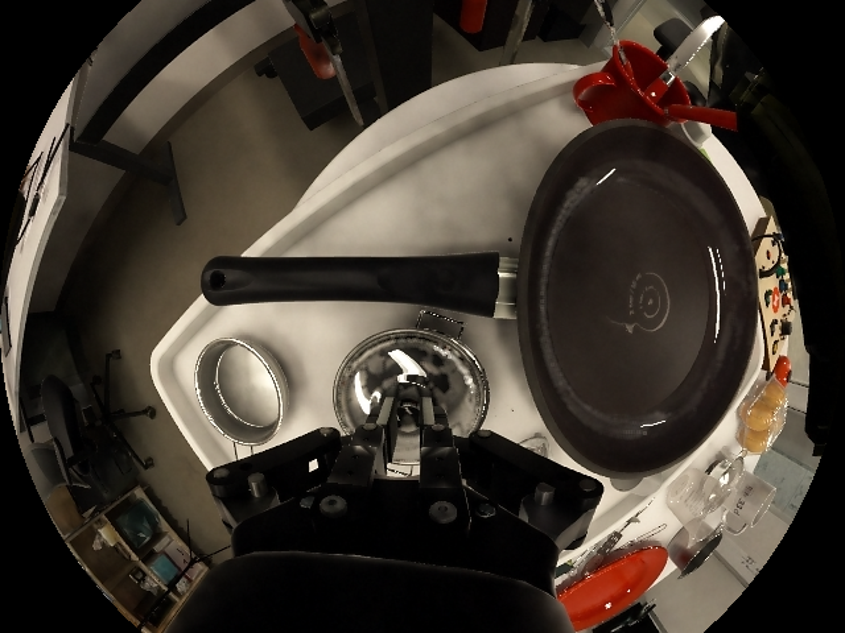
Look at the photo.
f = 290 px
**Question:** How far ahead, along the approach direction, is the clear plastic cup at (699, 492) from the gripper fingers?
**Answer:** Roughly 0.016 m

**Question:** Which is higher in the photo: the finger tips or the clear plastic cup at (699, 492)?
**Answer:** The finger tips

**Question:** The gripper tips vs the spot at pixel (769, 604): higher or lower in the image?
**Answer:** Higher

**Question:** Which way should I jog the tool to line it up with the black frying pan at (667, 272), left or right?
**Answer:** Right

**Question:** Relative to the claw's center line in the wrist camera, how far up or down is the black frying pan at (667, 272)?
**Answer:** 0.094 m up

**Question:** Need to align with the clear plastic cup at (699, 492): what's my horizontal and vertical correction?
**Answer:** 0.345 m right; 0.161 m down

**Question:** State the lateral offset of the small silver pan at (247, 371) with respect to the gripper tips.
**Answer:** 0.151 m left

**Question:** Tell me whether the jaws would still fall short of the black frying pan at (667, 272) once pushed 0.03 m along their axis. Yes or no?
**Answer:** Yes

